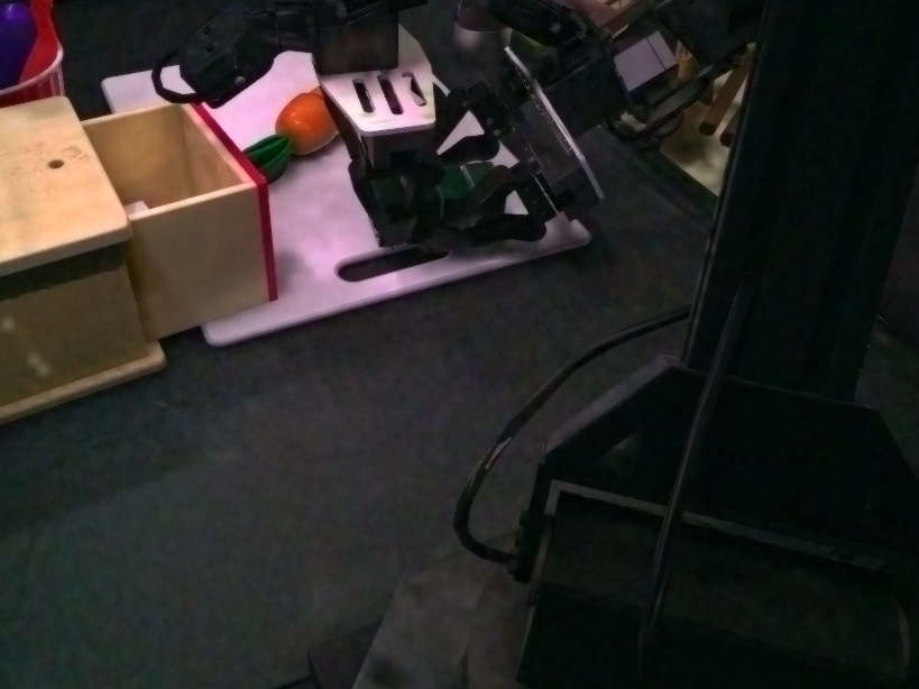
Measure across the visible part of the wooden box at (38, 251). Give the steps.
True size: about 18.2 cm
Endpoints: (7, 106), (72, 401)
Size in the image = sqrt((72 - 7)^2 + (401 - 106)^2) = 302 px
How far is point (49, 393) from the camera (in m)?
0.48
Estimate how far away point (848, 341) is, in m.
0.21
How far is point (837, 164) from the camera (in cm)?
20.2
